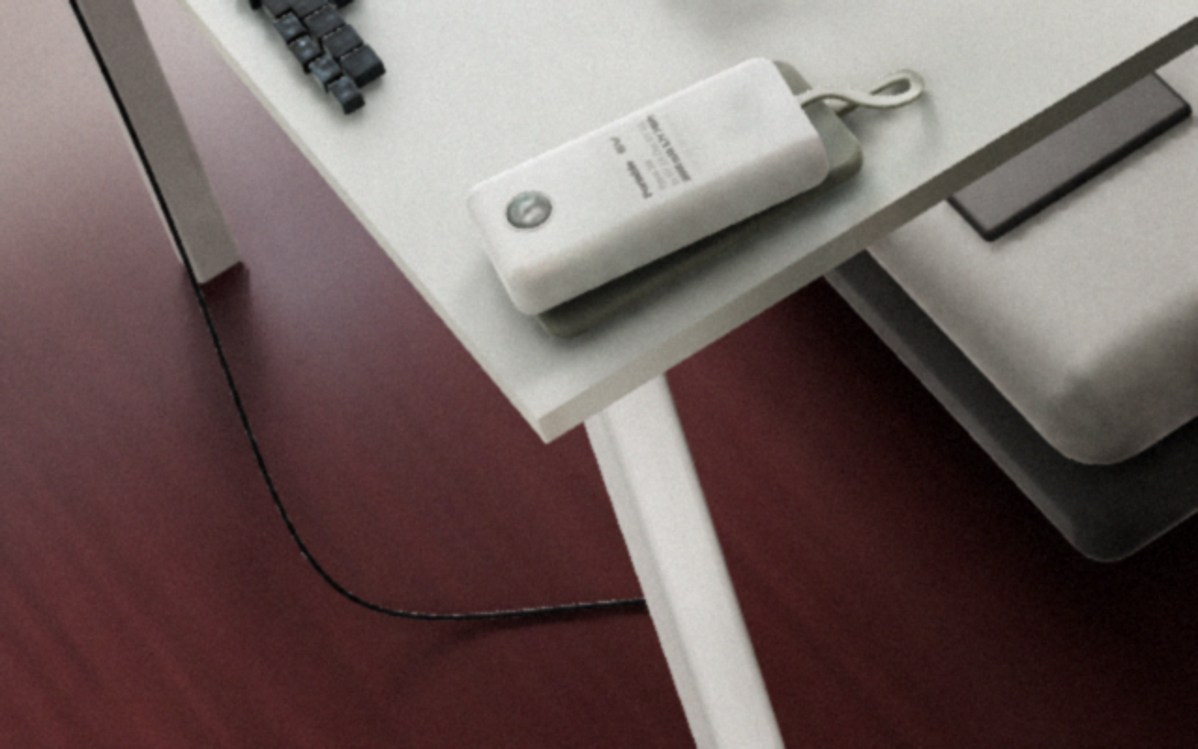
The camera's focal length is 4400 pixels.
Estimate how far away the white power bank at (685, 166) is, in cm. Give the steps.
True span ≈ 15.1 cm
Edge pixels: (488, 257), (804, 112)
Apparent span = √((804 - 488)² + (257 - 112)²) = 348 px
Distance = focal length · true span / apparent span = 4400 · 15.1 / 348 = 190.9 cm
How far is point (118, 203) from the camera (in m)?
3.017
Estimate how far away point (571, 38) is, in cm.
201.5
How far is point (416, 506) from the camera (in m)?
2.806
